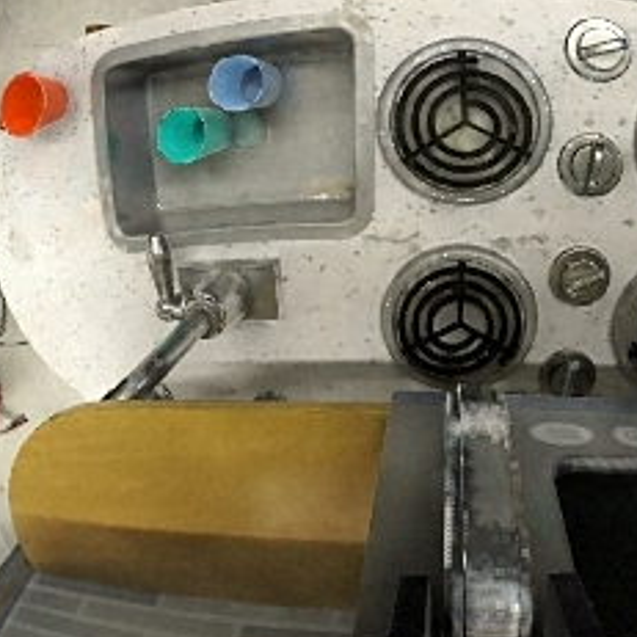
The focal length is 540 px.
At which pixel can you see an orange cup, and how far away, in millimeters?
(17, 117), 445 millimeters

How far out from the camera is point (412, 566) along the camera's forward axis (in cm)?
13.6

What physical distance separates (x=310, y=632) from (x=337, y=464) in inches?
4.42

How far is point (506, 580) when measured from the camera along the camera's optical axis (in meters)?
0.092

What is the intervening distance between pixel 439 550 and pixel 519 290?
322 mm

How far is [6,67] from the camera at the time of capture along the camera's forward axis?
103.7cm

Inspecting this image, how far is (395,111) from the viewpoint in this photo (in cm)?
39.7

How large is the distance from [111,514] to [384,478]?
18.6cm

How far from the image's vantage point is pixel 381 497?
164mm

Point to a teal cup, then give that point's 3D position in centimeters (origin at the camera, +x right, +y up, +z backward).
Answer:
[183,142], at (-13.2, 16.6, -49.1)

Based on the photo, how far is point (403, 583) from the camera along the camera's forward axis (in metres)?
0.106

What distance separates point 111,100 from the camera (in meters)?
0.457

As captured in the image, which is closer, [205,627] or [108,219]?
[205,627]

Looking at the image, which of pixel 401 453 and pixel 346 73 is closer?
pixel 401 453

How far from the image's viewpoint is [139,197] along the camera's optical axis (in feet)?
1.692

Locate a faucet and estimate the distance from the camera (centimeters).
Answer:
(164, 362), 34.7 centimeters

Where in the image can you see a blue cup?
(246, 92)

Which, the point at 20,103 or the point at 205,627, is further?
the point at 20,103

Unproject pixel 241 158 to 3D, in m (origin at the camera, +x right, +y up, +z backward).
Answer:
(-0.078, 0.154, -0.511)

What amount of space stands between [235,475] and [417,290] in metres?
0.240

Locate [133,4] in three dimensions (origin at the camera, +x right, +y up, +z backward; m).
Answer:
(-0.398, 0.626, -0.939)
